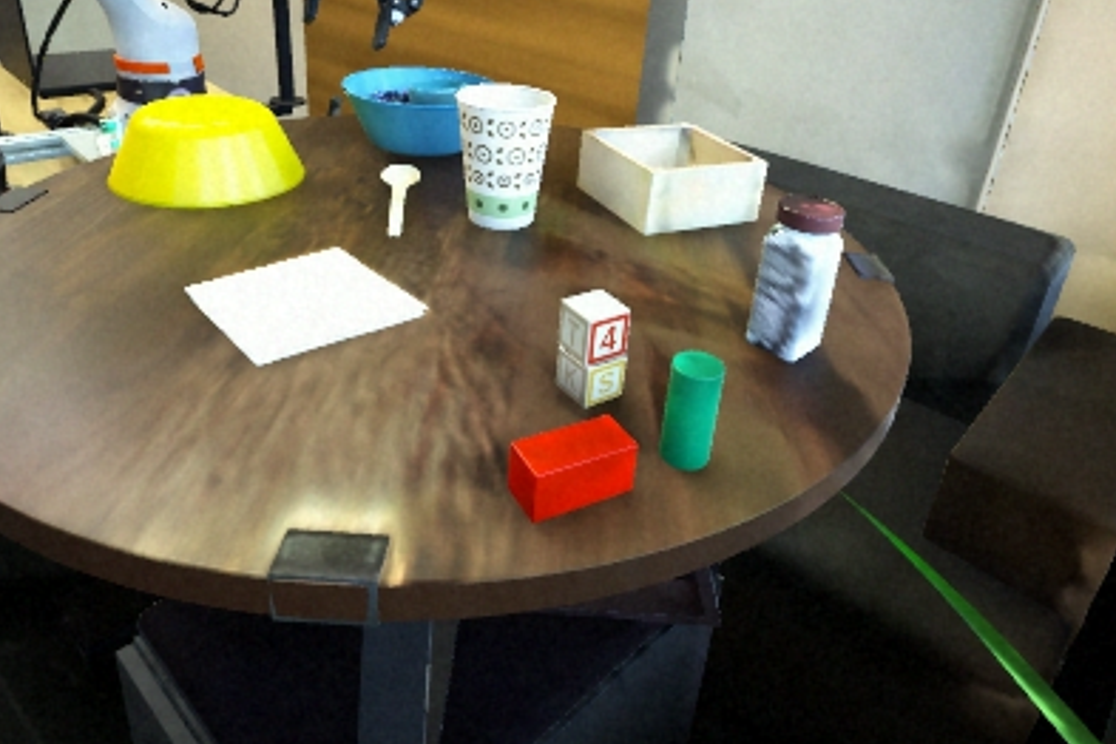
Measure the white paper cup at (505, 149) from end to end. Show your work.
True size ~ 13.4 cm
Edges: (505, 85), (505, 230)
Apparent size = 230 - 85 = 145 px
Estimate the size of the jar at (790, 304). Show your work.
True size ~ 9.0 cm
Edges: (780, 357), (805, 232)
Apparent size = sqrt((805 - 780)**2 + (357 - 232)**2) = 127 px
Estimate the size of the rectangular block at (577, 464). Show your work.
True size ~ 6.8 cm
Edges: (508, 487), (635, 445)
Apparent size = sqrt((635 - 508)**2 + (487 - 445)**2) = 134 px
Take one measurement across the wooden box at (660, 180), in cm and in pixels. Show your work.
True size ~ 18.5 cm
Edges: (576, 180), (763, 180)
Apparent size = 763 - 576 = 187 px
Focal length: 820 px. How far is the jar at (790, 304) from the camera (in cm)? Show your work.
Distance = focal length * true size / apparent size = 820 * 9.0 / 127 = 58.1 cm
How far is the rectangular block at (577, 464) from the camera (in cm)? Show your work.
Distance = focal length * true size / apparent size = 820 * 6.8 / 134 = 41.6 cm
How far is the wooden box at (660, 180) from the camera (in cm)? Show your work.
Distance = focal length * true size / apparent size = 820 * 18.5 / 187 = 81.1 cm
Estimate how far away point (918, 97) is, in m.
2.019
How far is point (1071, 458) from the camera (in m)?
1.256
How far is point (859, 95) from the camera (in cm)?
211.5
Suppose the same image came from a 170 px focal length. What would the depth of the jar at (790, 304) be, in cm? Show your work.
Distance = focal length * true size / apparent size = 170 * 9.0 / 127 = 12.0 cm
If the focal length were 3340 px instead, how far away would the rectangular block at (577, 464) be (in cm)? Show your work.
Distance = focal length * true size / apparent size = 3340 * 6.8 / 134 = 169.5 cm
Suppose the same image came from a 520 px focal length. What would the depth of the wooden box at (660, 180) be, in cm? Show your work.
Distance = focal length * true size / apparent size = 520 * 18.5 / 187 = 51.4 cm
